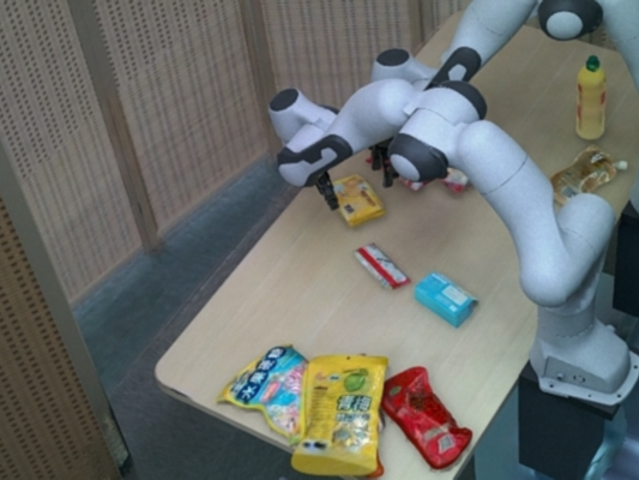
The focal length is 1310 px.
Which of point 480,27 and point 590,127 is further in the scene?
point 590,127

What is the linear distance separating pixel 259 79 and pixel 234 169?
318mm

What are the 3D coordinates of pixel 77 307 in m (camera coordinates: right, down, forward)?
(-0.710, 0.199, 3.852)

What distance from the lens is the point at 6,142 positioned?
3.347 meters

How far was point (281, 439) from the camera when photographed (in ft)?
8.672

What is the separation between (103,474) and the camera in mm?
2822

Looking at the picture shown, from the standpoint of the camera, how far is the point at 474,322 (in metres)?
2.785

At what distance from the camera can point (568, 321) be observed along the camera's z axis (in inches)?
98.35

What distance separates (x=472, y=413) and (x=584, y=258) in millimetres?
443

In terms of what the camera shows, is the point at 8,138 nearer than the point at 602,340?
No

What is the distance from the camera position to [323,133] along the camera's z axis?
106.74 inches

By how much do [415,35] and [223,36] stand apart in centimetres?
55.1

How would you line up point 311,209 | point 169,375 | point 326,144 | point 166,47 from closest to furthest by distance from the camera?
1. point 326,144
2. point 169,375
3. point 311,209
4. point 166,47

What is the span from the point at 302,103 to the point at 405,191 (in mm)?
439

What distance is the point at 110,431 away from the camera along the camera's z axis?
273.6cm

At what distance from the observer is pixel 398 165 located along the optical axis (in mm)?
2383

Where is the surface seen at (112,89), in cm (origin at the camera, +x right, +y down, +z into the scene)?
(-57.0, -41.4, 361.1)
